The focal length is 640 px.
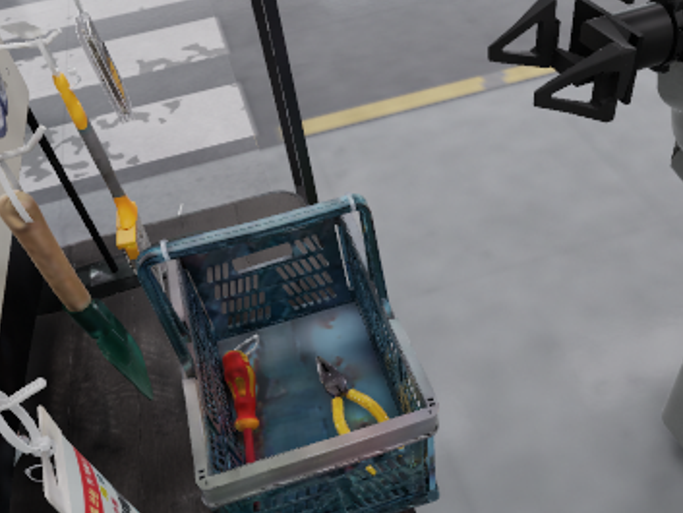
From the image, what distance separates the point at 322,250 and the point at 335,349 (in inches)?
4.60

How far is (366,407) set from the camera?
0.672 meters

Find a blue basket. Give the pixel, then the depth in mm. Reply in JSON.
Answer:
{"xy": [295, 440], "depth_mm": 666}

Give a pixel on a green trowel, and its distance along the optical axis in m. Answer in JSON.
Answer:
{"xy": [24, 223], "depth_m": 0.386}

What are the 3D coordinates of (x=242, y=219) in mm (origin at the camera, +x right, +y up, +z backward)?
(-141, 50, -962)

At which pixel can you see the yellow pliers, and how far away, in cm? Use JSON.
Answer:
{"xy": [335, 380], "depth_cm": 70.2}

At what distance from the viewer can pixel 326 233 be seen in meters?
0.728

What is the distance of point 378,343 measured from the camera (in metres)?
0.731

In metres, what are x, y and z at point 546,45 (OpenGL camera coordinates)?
(0.209, 0.210, -0.662)

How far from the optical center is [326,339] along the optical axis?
2.507 feet

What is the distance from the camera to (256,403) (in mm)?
709

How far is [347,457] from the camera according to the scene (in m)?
0.504

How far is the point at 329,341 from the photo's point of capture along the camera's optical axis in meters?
0.761

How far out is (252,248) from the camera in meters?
0.714
